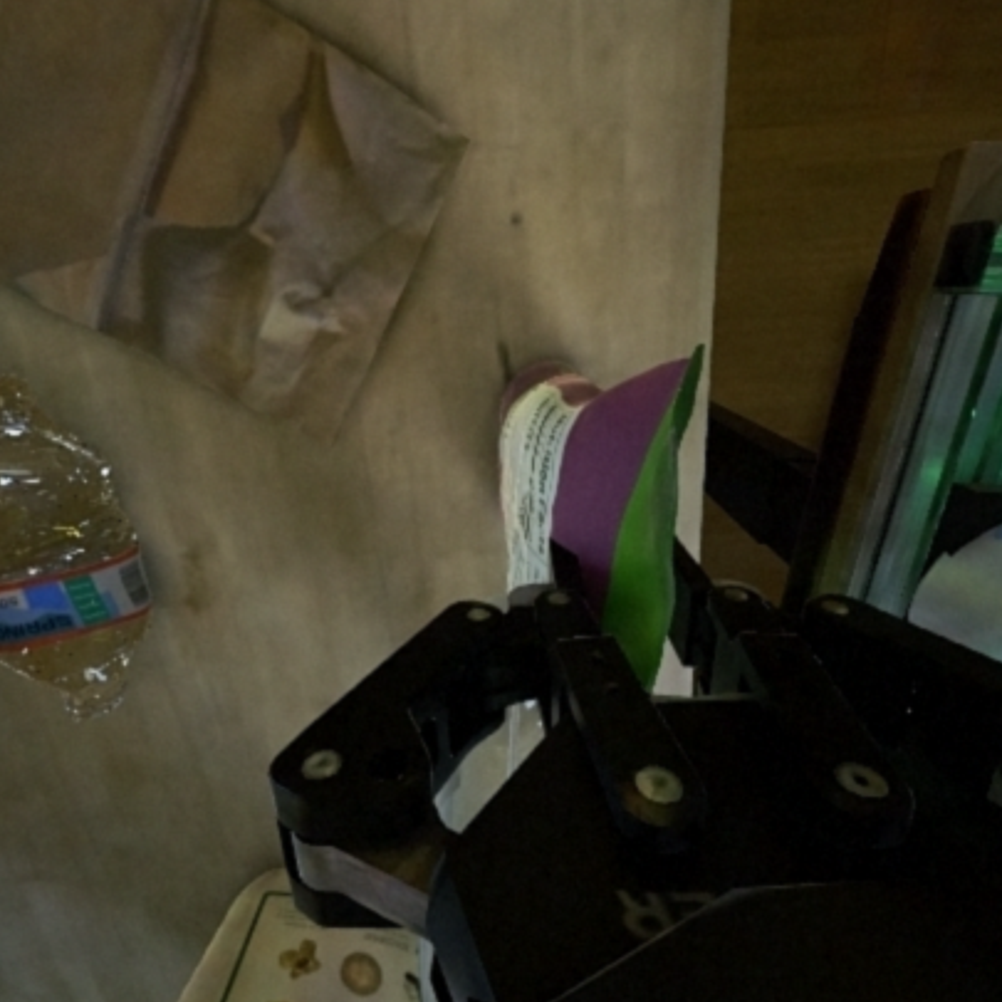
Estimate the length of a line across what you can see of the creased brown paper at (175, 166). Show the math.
True size ≈ 16.5 cm
Endpoints: (96, 329), (258, 0)
Apparent size = √((258 − 96)² + (329 − 0)²) = 367 px
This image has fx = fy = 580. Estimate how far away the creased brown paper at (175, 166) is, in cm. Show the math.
Distance from the camera = focal length × true size ÷ apparent size = 580 × 16.5 ÷ 367 = 26.1 cm
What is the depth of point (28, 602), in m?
0.289
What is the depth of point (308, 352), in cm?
29.5
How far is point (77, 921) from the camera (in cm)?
44.1
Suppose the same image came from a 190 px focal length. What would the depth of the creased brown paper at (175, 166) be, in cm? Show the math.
Distance from the camera = focal length × true size ÷ apparent size = 190 × 16.5 ÷ 367 = 8.5 cm
